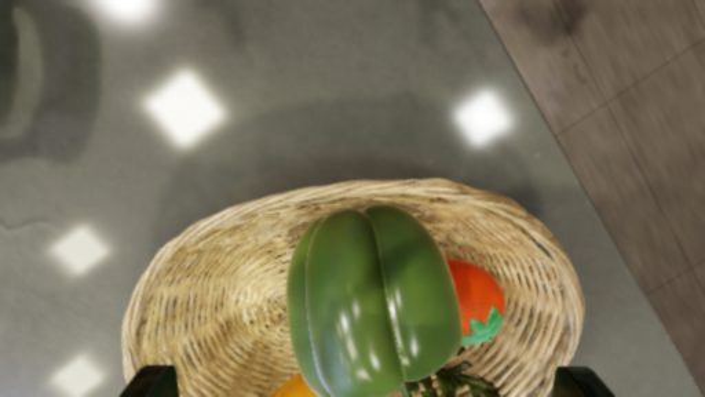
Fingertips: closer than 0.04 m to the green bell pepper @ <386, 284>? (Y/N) N
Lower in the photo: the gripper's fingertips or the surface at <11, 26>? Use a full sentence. The gripper's fingertips are lower in the photo.
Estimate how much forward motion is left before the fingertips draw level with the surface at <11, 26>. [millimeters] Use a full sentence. The surface at <11, 26> lies ahead of the gripper tips, along the gripper axis, by 138 mm.
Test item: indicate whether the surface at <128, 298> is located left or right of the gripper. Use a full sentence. To line up with the surface at <128, 298>, the gripper must shift left.
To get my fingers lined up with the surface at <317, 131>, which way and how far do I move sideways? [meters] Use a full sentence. To line the gripper up with the surface at <317, 131>, it needs to move 0.023 m to the left.
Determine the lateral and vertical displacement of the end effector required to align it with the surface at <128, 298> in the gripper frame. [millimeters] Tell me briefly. Go 141 mm to the left and 55 mm down.
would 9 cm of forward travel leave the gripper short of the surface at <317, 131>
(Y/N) Y
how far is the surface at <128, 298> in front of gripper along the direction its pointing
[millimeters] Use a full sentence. Depth-wise, along the approach, the surface at <128, 298> lies in front of the fingers by 141 mm.
